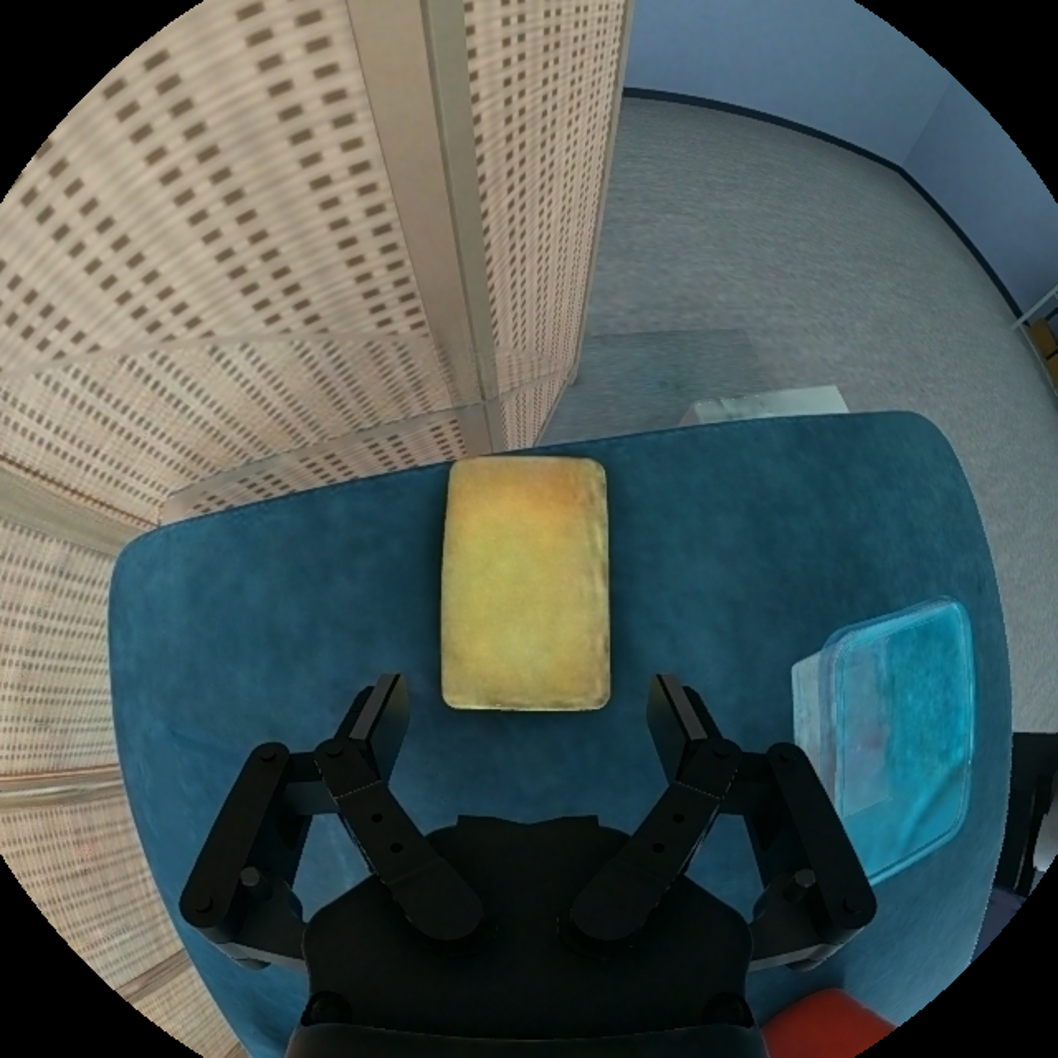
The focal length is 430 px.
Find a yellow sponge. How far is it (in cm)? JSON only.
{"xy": [498, 637], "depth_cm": 16.7}
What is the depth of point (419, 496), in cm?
21.8
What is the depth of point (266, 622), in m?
0.199
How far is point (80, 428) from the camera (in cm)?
20.1
